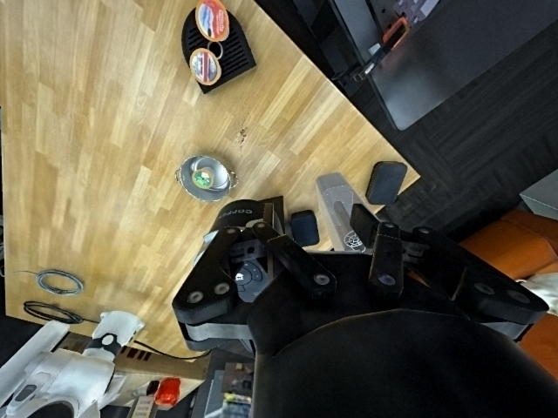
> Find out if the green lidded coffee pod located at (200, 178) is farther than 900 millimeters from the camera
No
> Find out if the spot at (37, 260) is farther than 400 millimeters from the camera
Yes
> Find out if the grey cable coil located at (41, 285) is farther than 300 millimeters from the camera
Yes
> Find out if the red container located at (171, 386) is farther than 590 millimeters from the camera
Yes
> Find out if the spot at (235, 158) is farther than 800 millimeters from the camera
No
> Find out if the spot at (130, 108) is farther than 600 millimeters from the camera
No
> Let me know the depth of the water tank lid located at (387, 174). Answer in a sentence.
The water tank lid located at (387, 174) appears at a camera distance of 473 millimeters.
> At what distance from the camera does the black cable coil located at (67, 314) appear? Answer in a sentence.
The distance from the camera to the black cable coil located at (67, 314) is 823 millimeters.
